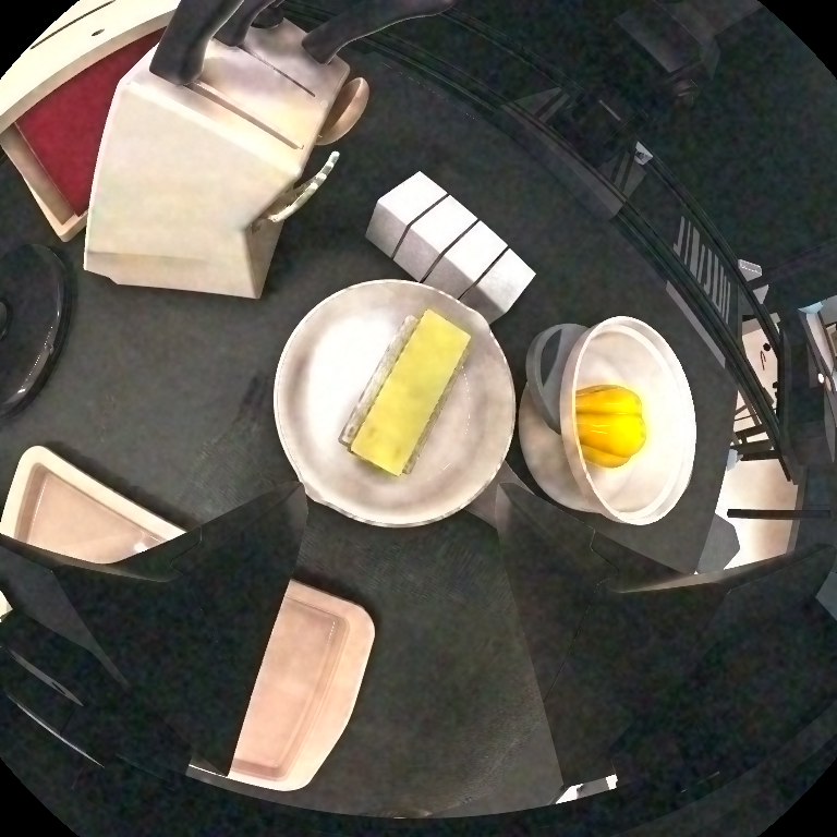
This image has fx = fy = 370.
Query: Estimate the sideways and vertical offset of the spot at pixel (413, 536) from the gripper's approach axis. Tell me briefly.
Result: Shift 0.2 centimeters to the right and 6.8 centimeters down.
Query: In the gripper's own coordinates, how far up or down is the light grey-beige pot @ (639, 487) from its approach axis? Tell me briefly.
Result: Move the gripper 5.8 centimeters down.
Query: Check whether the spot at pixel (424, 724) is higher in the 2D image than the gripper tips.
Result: No.
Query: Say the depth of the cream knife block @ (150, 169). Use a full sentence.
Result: The cream knife block @ (150, 169) has a depth from the camera of 7.6 centimeters.
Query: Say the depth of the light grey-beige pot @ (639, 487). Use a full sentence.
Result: The light grey-beige pot @ (639, 487) has a depth from the camera of 21.0 centimeters.
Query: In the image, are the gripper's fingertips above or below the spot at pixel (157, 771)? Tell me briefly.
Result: In the image, the gripper's fingertips are above the spot at pixel (157, 771).
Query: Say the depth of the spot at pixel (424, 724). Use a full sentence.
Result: The spot at pixel (424, 724) has a depth from the camera of 17.7 centimeters.
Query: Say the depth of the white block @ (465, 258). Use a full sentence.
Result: The white block @ (465, 258) has a depth from the camera of 17.8 centimeters.
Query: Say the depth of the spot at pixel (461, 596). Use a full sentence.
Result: The spot at pixel (461, 596) has a depth from the camera of 19.5 centimeters.
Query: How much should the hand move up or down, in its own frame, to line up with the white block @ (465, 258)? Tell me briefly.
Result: Shift 7.3 centimeters up.
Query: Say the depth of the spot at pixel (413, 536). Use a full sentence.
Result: The spot at pixel (413, 536) has a depth from the camera of 19.1 centimeters.
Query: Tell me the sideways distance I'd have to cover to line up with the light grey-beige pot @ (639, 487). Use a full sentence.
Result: With respect to the gripper tips, the lateral displacement of the light grey-beige pot @ (639, 487) is 14.9 centimeters to the right.
